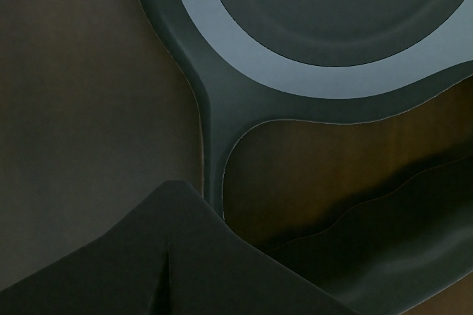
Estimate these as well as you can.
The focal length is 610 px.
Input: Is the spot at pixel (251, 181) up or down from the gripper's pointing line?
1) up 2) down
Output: 2) down
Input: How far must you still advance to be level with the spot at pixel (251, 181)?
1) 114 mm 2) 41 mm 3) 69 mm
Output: 3) 69 mm
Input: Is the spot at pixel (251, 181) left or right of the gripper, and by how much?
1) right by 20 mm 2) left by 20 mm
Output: 1) right by 20 mm
